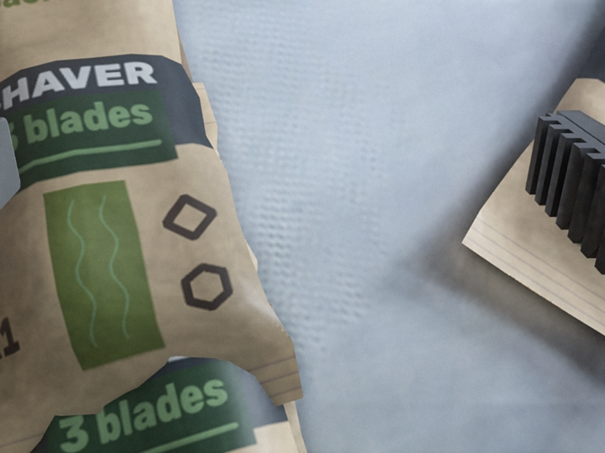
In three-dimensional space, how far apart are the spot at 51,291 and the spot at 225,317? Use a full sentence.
As the crow flies, the spot at 51,291 to the spot at 225,317 is 3.4 centimetres.
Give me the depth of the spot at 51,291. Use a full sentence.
Along the camera's viewing axis, the spot at 51,291 is 12.1 centimetres out.
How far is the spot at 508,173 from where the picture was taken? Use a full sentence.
The spot at 508,173 has a depth from the camera of 16.1 centimetres.
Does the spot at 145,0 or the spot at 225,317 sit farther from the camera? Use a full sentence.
Measured from the camera, the farther of the spot at 145,0 and the spot at 225,317 is the spot at 145,0.
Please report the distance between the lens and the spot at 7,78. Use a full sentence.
The distance between the lens and the spot at 7,78 is 14.2 centimetres.
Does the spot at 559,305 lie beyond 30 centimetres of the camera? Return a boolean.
False
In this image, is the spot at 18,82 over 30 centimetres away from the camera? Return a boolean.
False
